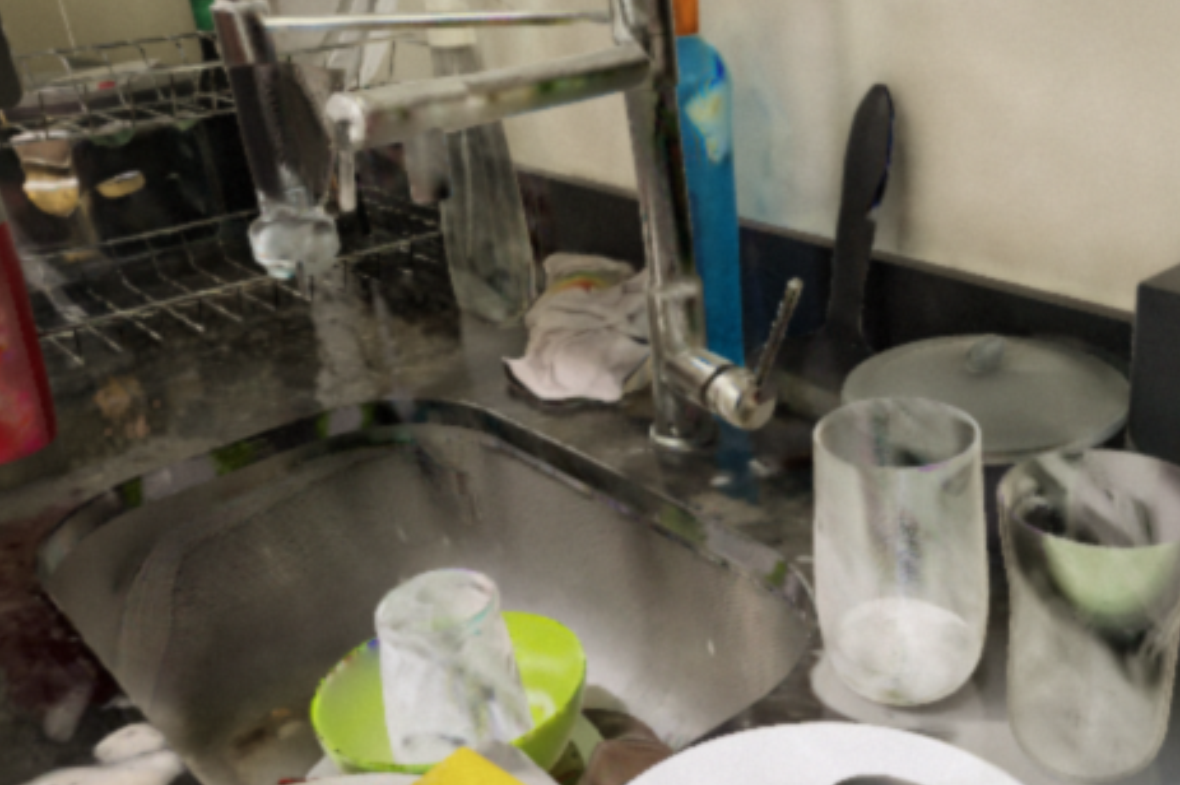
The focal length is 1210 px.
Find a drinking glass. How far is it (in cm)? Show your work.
Pixel: (885, 523)
Opposite edges: (898, 397), (904, 705)
Span in the image = sqrt((904 - 898)^2 + (705 - 397)^2) = 308 px
Actual span: about 12.9 cm
Depth = focal length * actual span / span in the image = 1210 * 12.9 / 308 = 50.7 cm
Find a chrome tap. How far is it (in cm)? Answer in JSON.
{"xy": [396, 110], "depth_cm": 53.5}
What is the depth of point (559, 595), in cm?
83.9
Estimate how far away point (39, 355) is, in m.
0.74
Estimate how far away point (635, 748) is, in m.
0.69
